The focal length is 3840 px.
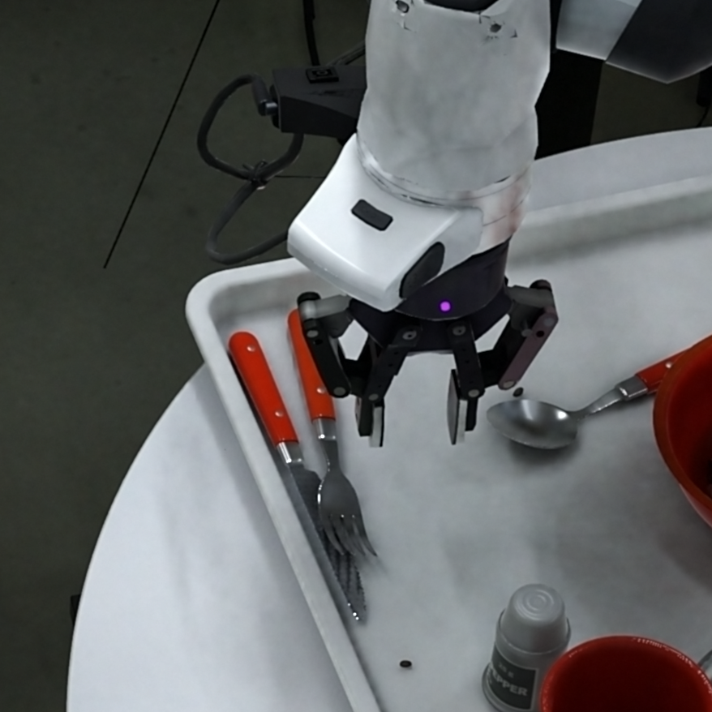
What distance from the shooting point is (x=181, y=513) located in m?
2.10

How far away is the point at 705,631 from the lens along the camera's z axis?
81.24 inches

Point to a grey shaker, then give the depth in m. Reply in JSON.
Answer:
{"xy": [531, 633], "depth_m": 1.973}

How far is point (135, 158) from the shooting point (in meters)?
3.31

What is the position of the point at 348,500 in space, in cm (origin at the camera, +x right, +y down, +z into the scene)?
(-0.4, 7.9, 210.6)

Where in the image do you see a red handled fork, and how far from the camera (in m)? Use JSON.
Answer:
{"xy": [331, 495], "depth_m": 2.104}

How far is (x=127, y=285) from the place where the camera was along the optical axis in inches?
126.16

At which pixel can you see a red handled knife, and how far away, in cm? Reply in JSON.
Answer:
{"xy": [255, 374], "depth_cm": 215.4}

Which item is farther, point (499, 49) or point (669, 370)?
point (669, 370)

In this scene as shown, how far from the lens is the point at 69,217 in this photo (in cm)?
325.3

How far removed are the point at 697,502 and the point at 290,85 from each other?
33.0cm

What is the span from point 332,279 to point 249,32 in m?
1.59

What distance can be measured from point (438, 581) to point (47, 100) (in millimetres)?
1354

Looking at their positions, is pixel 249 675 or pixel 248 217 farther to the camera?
pixel 248 217

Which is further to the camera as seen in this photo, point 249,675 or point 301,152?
point 301,152

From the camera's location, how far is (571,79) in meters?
2.54

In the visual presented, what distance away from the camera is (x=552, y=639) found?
6.491ft

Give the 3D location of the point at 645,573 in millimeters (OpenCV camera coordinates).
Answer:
(157, 119, 2088)

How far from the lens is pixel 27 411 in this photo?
122.18 inches

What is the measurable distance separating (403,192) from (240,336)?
34.1 cm
